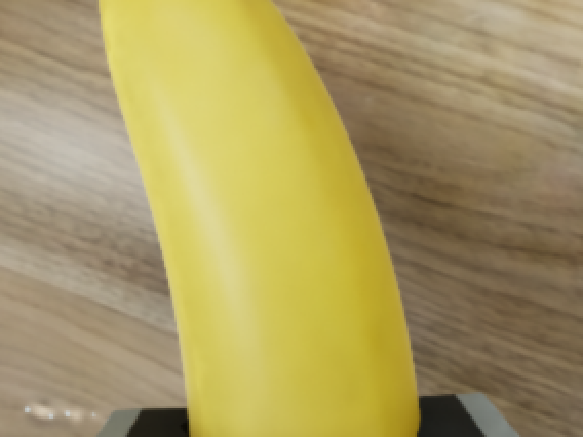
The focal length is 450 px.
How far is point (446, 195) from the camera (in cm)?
16.5
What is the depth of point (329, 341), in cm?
5.7
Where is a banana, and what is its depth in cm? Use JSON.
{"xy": [308, 411], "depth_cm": 5.5}
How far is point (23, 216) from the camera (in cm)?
16.6
